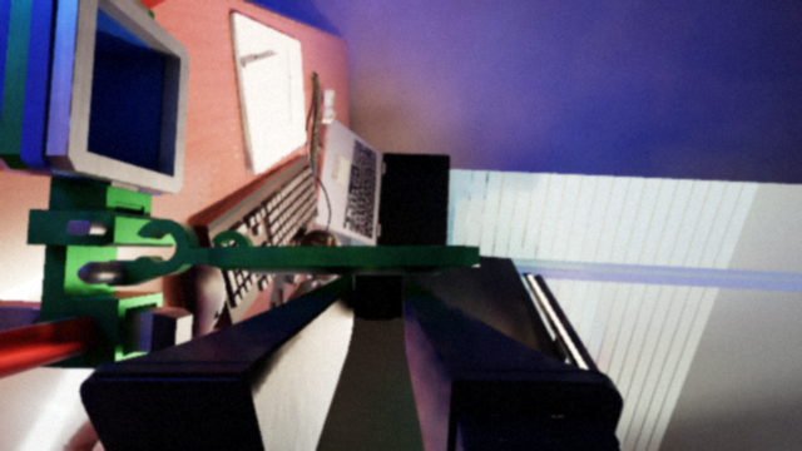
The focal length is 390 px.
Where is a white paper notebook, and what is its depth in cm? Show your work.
Location: (270, 120)
Edges: (263, 25), (278, 161)
Size in pixels = √((278 − 263)² + (161 − 25)²) = 137 px
True size ≈ 21.5 cm
Depth = focal length × true size ÷ size in pixels = 390 × 21.5 ÷ 137 = 61.2 cm
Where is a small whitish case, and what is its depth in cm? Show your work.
Location: (326, 117)
Edges: (328, 89), (328, 124)
Size in pixels = 124 − 89 = 35 px
True size ≈ 8.8 cm
Depth = focal length × true size ÷ size in pixels = 390 × 8.8 ÷ 35 = 98.1 cm
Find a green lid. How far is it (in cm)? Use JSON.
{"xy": [376, 278], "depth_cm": 12.7}
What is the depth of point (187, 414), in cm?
6.6
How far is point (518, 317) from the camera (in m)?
0.873
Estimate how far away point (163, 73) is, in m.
0.177
